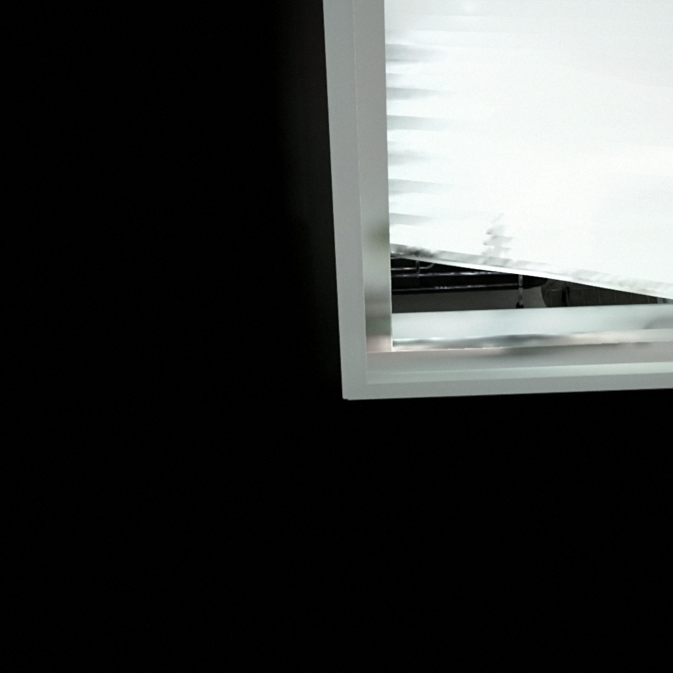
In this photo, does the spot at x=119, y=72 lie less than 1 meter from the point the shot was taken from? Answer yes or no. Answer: No.
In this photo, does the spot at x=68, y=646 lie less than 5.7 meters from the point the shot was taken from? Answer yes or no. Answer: Yes.
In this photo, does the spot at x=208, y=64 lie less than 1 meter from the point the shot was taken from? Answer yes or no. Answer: No.
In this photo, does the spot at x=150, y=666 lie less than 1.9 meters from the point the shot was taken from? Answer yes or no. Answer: No.
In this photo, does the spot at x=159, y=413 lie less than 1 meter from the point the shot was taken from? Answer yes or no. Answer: No.
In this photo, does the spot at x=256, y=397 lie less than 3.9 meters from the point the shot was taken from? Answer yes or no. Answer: Yes.
